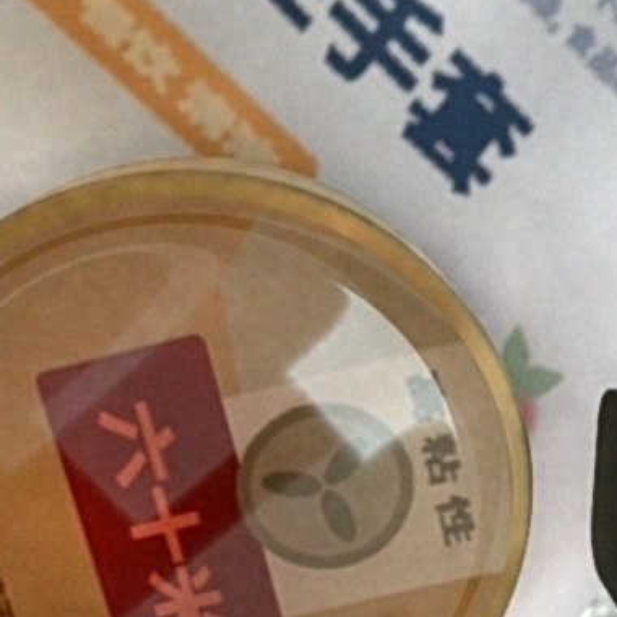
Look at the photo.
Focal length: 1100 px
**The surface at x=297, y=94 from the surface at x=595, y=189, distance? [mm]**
40 mm

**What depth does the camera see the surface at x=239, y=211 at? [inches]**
4.6 in

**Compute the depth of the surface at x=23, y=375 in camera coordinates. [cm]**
12.1 cm

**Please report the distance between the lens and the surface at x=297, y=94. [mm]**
138 mm

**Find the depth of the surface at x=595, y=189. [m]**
0.143 m

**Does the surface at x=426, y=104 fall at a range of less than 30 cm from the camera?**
yes

